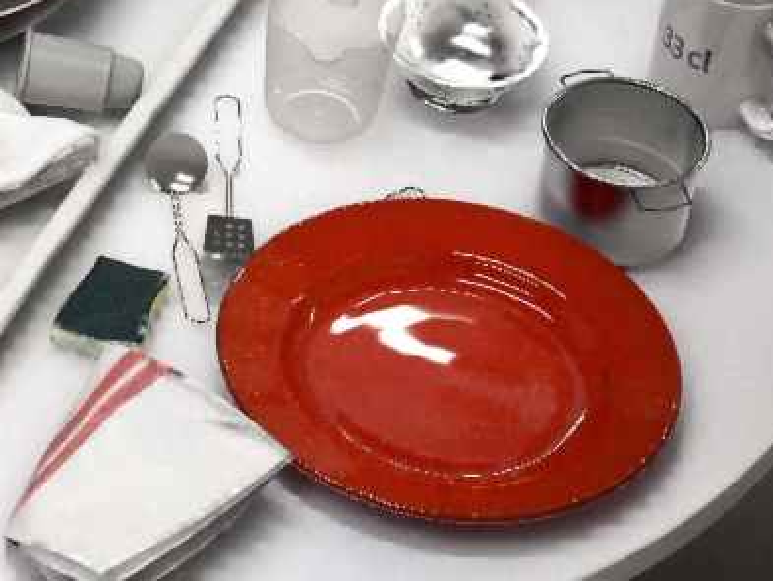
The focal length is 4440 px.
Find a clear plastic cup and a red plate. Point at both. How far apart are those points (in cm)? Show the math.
Clear plastic cup: at (313, 16), depth ≈ 262.6 cm
Red plate: at (494, 320), depth ≈ 250.5 cm
Gap across the image ≈ 20.0 cm
Depth gap = 262.6 - 250.5 = 12.1 cm
Distance = √(gap across the image² + depth gap²) = √(20.0² + 12.1²) = 23.4 cm
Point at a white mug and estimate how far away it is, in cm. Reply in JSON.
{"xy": [703, 42], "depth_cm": 261.6}
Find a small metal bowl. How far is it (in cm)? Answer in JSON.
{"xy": [494, 65], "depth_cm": 266.5}
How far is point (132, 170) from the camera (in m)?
2.577
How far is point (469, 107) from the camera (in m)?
2.645
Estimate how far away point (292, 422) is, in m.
2.405
